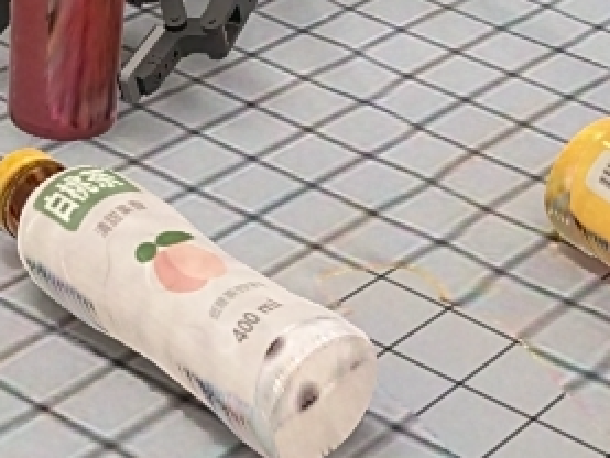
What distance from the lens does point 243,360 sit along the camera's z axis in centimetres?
83.5

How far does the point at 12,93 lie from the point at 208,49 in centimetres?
10.2

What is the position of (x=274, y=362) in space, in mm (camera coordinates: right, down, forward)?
(-12, 52, 827)

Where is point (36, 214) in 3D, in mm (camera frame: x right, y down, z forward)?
(-116, -6, 920)

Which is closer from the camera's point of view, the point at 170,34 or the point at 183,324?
the point at 183,324

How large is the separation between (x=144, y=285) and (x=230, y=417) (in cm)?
7.2

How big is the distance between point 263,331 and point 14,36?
296 millimetres

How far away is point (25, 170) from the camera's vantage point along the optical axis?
95.0cm

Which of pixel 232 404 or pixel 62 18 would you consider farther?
pixel 62 18

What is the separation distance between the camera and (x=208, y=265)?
0.88 metres

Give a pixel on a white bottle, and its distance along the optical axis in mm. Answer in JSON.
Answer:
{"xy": [267, 360], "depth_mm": 829}

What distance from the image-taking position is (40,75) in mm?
1062

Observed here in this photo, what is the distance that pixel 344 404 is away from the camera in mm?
860

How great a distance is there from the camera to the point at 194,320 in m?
0.86

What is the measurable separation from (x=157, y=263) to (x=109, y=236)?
1.10 inches

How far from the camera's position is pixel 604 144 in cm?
100.6

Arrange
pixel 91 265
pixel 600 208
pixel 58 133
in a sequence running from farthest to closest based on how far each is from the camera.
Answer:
pixel 58 133, pixel 600 208, pixel 91 265

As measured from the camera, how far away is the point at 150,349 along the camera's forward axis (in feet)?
2.89
